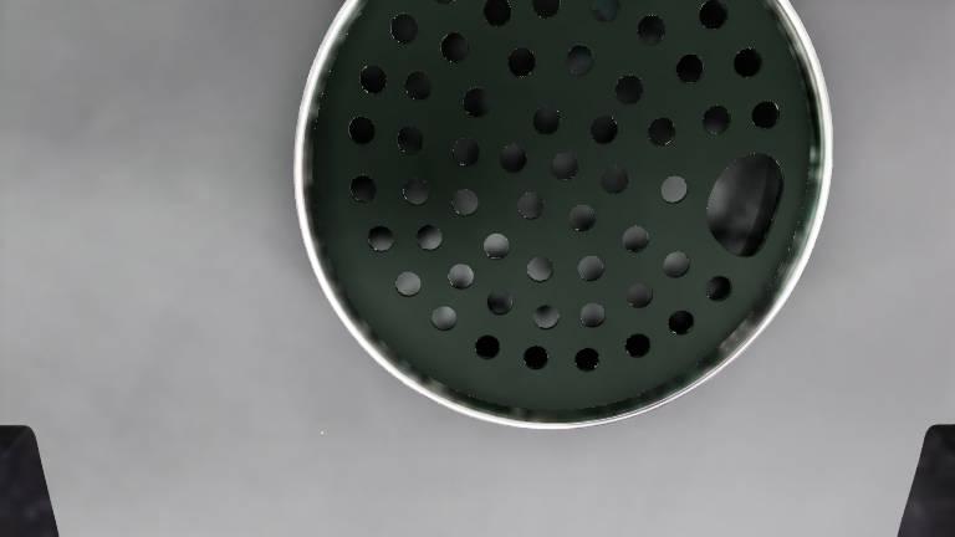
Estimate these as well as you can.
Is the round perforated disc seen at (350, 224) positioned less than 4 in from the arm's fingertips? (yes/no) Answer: yes
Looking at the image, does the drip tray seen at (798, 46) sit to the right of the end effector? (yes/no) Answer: yes
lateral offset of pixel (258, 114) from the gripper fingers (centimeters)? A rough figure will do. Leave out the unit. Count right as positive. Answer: -5
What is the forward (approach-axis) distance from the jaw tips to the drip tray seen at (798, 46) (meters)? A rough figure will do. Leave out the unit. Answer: 0.06
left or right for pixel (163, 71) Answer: left
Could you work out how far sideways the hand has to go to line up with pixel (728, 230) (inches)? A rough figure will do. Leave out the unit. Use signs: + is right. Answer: 2
